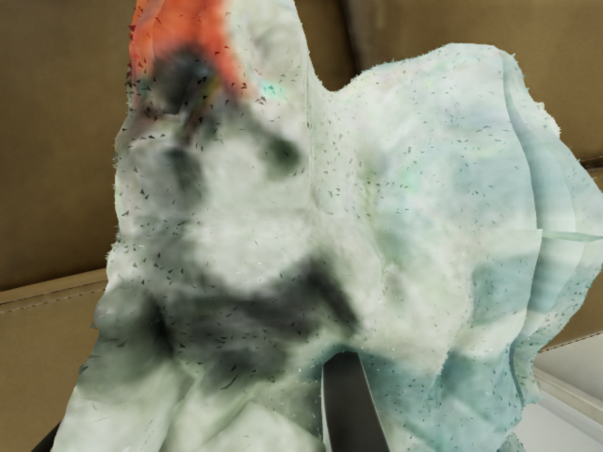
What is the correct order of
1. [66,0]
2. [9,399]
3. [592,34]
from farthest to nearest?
1. [66,0]
2. [592,34]
3. [9,399]

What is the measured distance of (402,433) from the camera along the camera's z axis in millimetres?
65

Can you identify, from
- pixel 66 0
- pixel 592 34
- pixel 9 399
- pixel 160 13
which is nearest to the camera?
pixel 160 13

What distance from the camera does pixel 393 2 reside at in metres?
0.32

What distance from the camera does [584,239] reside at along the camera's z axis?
0.07 metres

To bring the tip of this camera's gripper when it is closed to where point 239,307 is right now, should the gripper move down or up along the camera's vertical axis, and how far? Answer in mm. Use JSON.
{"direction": "up", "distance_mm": 23}

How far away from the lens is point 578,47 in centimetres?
20.2

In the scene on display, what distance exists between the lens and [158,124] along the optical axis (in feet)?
0.15

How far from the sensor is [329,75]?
1.380ft

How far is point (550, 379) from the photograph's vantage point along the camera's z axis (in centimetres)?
51.2

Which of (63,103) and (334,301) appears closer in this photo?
(334,301)

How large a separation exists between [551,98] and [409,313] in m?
0.25

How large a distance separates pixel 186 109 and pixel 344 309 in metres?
0.04

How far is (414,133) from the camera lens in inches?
2.45

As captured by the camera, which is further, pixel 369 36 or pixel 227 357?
pixel 369 36

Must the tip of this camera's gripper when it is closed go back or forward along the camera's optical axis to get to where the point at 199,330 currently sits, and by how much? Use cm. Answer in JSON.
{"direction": "back", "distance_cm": 2.3}

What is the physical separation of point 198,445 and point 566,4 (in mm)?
300

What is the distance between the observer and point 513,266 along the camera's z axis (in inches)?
2.44

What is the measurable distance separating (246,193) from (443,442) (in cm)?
6.5

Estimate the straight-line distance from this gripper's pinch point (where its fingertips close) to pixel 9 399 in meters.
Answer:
0.16

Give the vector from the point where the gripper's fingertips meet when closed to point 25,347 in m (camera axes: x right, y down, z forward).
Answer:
(-0.124, 0.026, 0.086)

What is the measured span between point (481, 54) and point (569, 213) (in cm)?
3.7

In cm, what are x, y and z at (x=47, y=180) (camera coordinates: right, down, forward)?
(-29.9, -5.4, 36.8)

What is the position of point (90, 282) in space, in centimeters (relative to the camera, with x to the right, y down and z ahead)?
(-11.3, 3.0, 16.7)

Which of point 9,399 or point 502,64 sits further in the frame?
point 9,399

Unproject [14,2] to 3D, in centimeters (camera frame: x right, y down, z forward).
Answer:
(-33.2, -25.9, 36.1)
